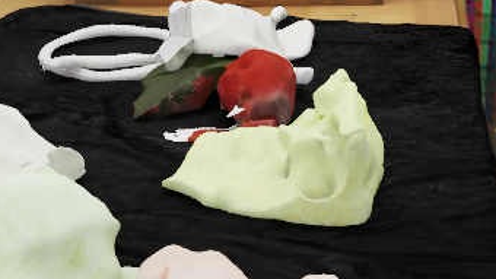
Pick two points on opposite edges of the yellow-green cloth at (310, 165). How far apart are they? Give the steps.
Real size: about 15.4 cm
Edges: (218, 208), (379, 133)
Size in pixels = sqrt((379 - 218)^2 + (208 - 133)^2) = 178 px
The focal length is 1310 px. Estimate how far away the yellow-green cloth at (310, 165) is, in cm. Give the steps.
Distance = focal length * real size / size in pixels = 1310 * 15.4 / 178 = 113.3 cm
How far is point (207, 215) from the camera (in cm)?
112.8
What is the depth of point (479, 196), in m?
1.19
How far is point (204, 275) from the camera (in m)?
0.85
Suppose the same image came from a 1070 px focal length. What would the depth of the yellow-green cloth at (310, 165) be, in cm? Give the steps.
Distance = focal length * real size / size in pixels = 1070 * 15.4 / 178 = 92.6 cm
